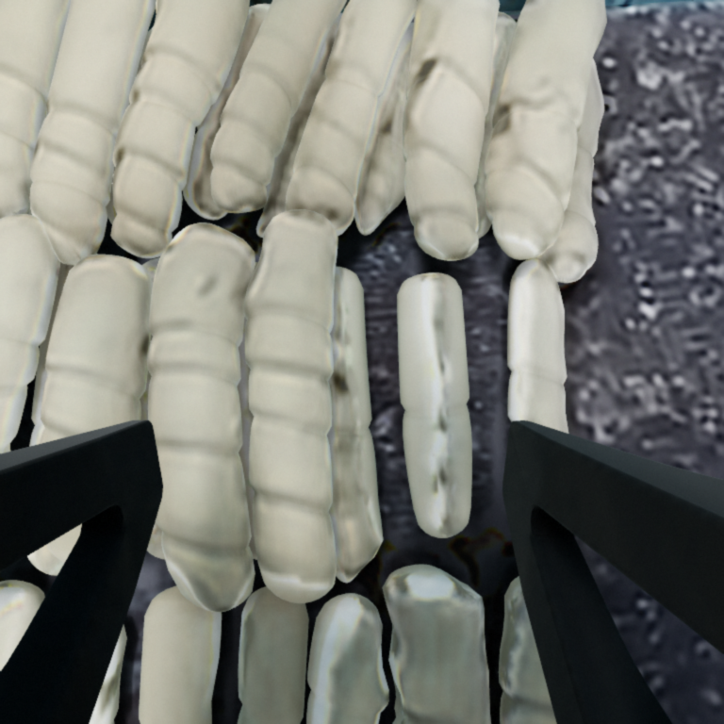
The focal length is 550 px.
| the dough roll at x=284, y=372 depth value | 133 mm |
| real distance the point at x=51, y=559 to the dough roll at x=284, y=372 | 77 mm |
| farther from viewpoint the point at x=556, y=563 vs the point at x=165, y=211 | The point at x=165, y=211 |
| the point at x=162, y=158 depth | 152 mm |
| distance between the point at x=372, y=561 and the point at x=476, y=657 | 36 mm |
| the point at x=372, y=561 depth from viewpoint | 153 mm |
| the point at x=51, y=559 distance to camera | 141 mm |
